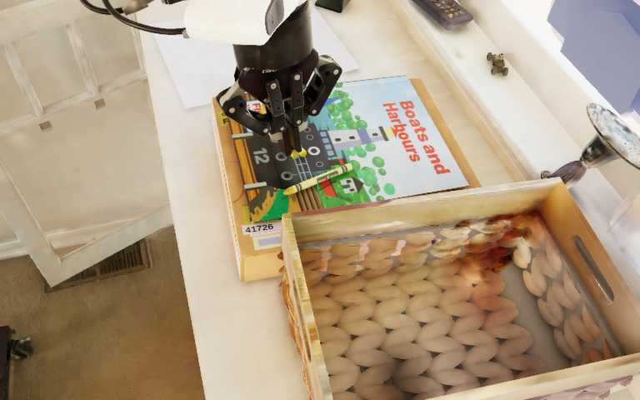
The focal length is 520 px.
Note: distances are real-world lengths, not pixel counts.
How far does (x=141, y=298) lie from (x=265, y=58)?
1452 millimetres

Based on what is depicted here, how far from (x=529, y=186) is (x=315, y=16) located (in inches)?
20.87

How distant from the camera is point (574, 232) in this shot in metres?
0.520

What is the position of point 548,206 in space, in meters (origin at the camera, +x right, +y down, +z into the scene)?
(0.242, 0.007, 0.554)

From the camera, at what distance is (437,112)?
0.697 m

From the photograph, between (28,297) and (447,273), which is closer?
(447,273)

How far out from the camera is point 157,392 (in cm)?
154.5

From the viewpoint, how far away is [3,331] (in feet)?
4.966

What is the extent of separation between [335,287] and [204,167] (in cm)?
24.0

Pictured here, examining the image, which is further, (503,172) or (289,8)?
(503,172)

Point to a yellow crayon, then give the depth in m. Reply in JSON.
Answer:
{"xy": [302, 185], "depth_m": 0.577}

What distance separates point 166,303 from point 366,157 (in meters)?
1.296

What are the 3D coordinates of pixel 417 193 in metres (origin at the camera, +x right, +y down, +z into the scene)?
(0.111, -0.007, 0.593)

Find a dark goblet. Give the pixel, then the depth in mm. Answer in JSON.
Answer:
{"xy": [609, 140], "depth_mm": 565}

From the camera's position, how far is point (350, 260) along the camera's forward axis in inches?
21.42

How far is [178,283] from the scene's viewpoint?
1.772m

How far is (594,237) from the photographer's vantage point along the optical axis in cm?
49.8

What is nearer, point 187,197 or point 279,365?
point 279,365

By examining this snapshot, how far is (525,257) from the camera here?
0.594m
